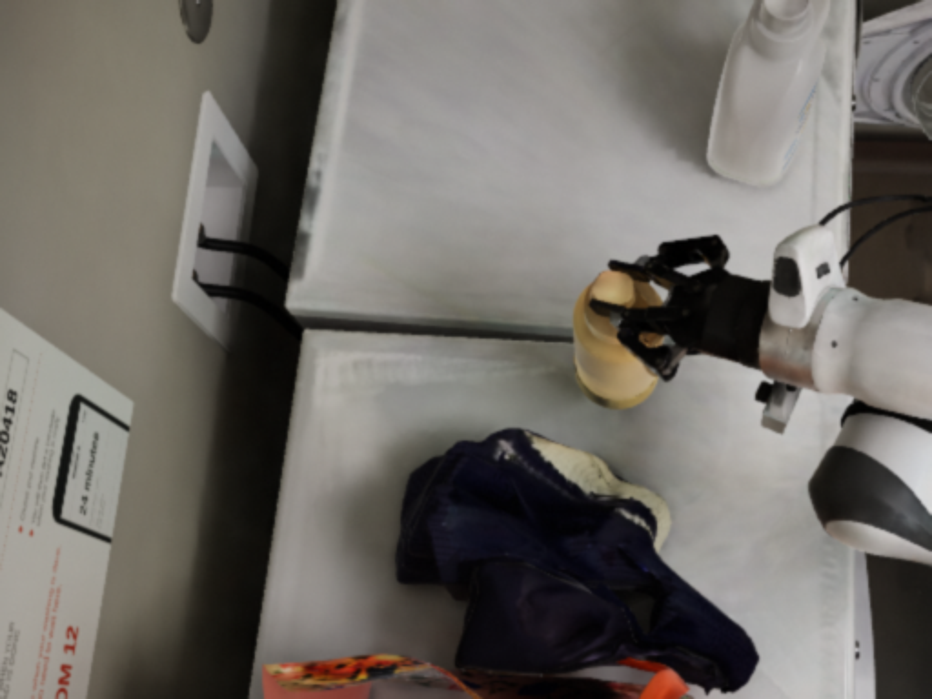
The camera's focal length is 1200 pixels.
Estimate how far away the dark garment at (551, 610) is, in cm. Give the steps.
Real size: about 10.2 cm
Endpoints: (548, 674), (554, 570)
Size in pixels = sqrt((554 - 548)^2 + (674 - 570)^2) = 104 px
Depth = focal length * real size / size in pixels = 1200 * 10.2 / 104 = 117.7 cm
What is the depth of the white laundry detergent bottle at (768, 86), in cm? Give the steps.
Real size: about 10.6 cm
Endpoints: (721, 74), (813, 98)
Size in pixels = sqrt((813 - 721)^2 + (98 - 74)^2) = 95 px
Depth = focal length * real size / size in pixels = 1200 * 10.6 / 95 = 133.9 cm
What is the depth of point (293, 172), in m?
1.938
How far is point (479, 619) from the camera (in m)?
1.142
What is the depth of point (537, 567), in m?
1.182
